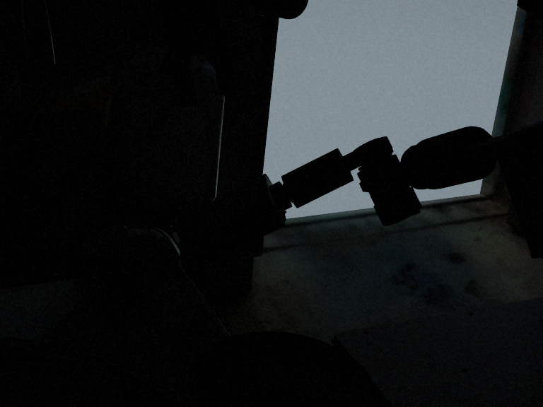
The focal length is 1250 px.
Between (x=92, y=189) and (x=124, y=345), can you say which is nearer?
(x=124, y=345)

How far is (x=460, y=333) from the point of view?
2.306 meters

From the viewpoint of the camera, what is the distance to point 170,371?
1.493m

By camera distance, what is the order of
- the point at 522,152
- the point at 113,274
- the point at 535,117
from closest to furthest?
1. the point at 522,152
2. the point at 113,274
3. the point at 535,117

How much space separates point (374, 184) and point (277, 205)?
127 mm

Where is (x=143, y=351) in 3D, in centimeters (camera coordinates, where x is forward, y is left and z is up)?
(152.3, 15.5, -18.0)

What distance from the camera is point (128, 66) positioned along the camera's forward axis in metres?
2.363

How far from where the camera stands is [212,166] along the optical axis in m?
2.441

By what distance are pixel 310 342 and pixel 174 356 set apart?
0.573ft

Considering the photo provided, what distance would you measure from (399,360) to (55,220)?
26.22 inches

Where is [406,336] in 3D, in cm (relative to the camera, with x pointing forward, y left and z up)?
(228.0, -24.7, -24.3)

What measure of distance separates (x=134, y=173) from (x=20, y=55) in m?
0.309

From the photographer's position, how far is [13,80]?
2174 mm

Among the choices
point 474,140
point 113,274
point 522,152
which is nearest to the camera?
point 522,152

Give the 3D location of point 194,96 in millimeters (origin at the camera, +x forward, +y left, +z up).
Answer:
(1767, 109, 151)

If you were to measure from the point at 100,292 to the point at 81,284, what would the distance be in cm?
3.3

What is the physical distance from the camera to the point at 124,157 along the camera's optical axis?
7.872 feet

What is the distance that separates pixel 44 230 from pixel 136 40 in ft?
1.423

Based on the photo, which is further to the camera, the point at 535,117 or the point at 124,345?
the point at 535,117

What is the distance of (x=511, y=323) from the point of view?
7.724 ft

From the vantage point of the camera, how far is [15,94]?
2.123 m

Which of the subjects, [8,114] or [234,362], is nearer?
[234,362]

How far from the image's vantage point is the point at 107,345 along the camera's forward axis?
1526mm
